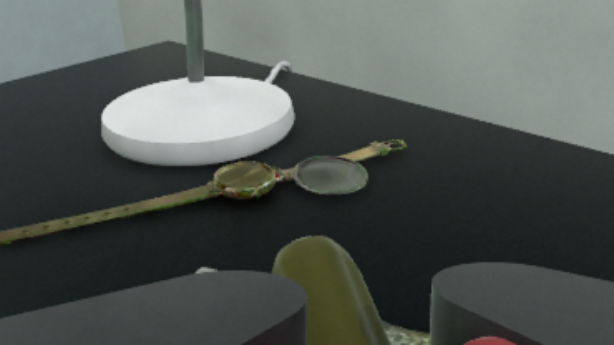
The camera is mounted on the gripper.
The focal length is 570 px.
[request] Looking at this photo, what's the depth of the point at <555, 286>?
[reply] About 0.088 m
[request] The watch back cover near <327, 168> is how far from the camera?
[reply] About 0.300 m
[request] Distance of the gold watch near <229, 183> from the lens?
[reply] About 0.280 m
